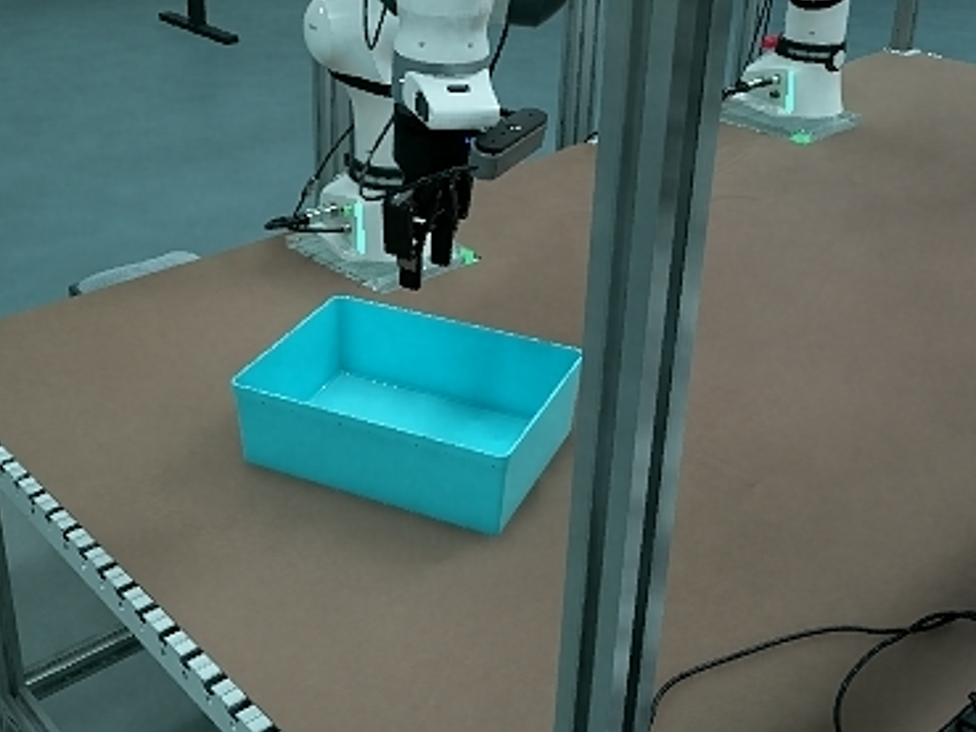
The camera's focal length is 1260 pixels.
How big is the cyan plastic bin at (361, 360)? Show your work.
Physical size: about 36.0 cm
Edges: (238, 374), (557, 447)
Size in pixels = sqrt((557 - 238)^2 + (447 - 374)^2) = 327 px
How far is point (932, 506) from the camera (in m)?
1.32
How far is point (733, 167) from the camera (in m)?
2.26
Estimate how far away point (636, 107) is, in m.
0.58
